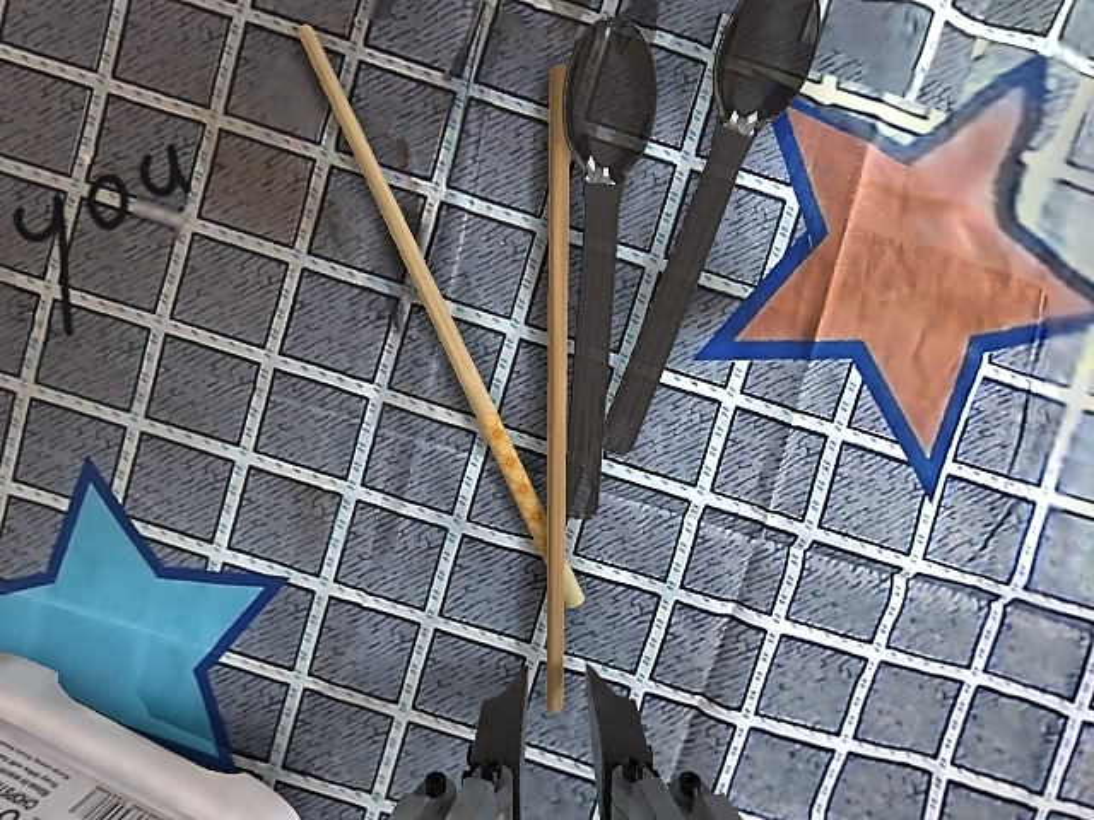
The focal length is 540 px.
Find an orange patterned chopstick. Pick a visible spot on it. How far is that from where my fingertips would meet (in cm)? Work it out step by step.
Where the fingertips would meet: pixel (556, 671), depth ≈ 19.5 cm
Orange patterned chopstick: pixel (411, 260), depth ≈ 20.0 cm
Ahead = object depth − fingertip depth = 20.0 − 19.5 = 0.5 cm
Right of the fingertips ≈ -5.4 cm
Down from the fingertips ≈ -15.1 cm
Distance = √(ahead² + right² + down²) = √(0.5² + (-5.4)² + (-15.1)²) = 16.0 cm
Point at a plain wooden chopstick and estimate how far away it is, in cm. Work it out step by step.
Location: (554, 632)
Edges: (555, 711), (559, 64)
Apparent size = √((559 − 555)² + (711 − 64)²) = 647 px
Physical size ≈ 23.9 cm
Distance = focal length × physical size / apparent size = 540 × 23.9 / 647 = 19.9 cm
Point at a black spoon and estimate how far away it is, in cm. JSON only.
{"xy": [612, 99], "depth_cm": 20.1}
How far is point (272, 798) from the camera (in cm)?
21.5
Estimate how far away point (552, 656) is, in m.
0.20
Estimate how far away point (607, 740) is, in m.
0.14
